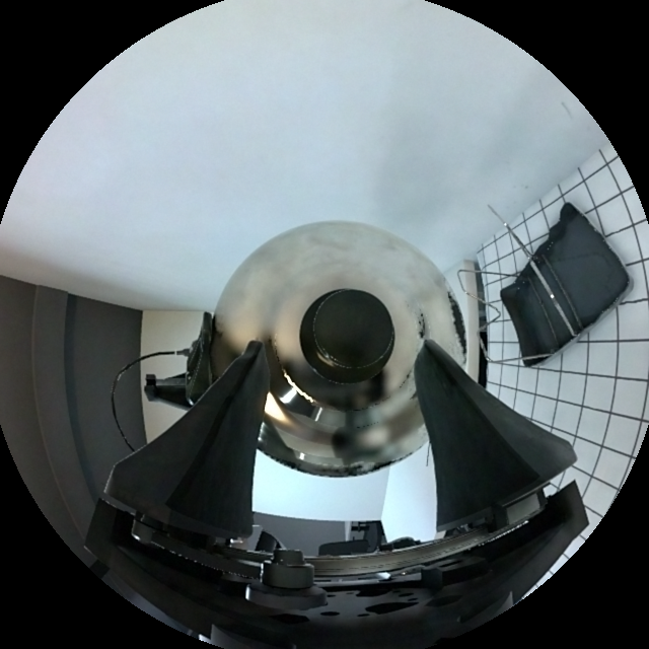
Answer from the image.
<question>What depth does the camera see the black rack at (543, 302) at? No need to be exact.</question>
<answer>24 cm.</answer>
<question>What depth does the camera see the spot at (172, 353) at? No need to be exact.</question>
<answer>25 cm.</answer>
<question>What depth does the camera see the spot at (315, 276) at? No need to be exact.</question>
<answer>14 cm.</answer>
